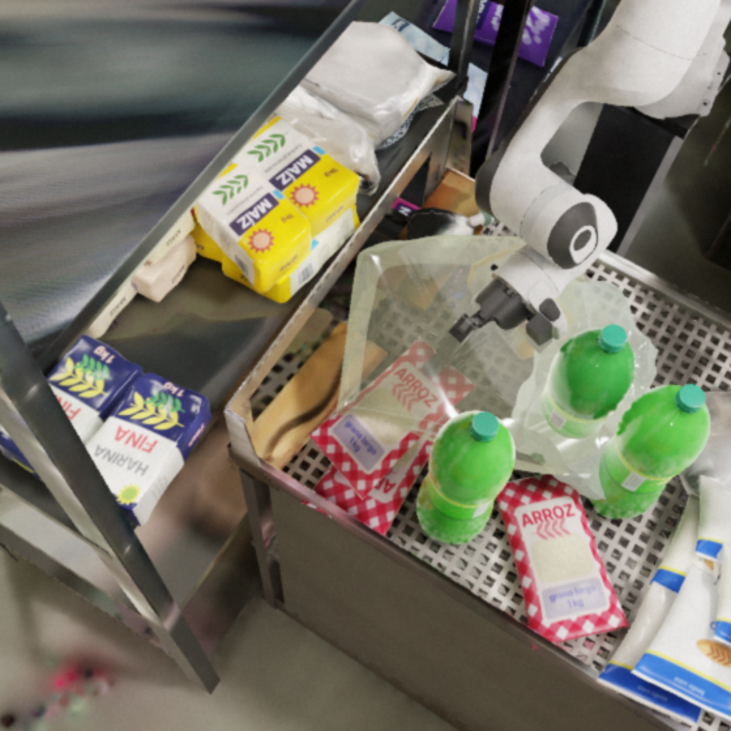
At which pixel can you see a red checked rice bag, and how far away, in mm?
(572, 576), 1358 mm

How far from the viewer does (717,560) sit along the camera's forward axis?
1.336 metres

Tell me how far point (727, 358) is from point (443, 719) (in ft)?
3.542

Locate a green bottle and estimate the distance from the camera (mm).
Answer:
(469, 474), 1159 mm

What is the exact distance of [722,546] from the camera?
1332 millimetres

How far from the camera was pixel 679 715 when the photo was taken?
1.270 metres

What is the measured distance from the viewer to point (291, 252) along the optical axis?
1287mm

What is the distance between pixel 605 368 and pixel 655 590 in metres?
0.350

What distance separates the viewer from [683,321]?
1.592m

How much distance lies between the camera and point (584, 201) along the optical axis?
4.249ft

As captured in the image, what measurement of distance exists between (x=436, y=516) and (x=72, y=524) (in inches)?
18.38

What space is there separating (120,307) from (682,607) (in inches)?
33.28

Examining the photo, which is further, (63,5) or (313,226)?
(313,226)

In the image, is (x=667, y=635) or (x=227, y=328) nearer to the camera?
(x=667, y=635)

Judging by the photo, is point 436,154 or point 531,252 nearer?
point 531,252

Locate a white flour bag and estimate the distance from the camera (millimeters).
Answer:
(683, 560), 1353 millimeters

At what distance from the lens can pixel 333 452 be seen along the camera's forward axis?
1.388 metres

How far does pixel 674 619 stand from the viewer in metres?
1.285

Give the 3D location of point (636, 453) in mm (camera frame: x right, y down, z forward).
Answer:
(334, 108, 1228)

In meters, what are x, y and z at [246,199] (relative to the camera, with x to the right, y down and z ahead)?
(-0.158, -0.220, 1.305)
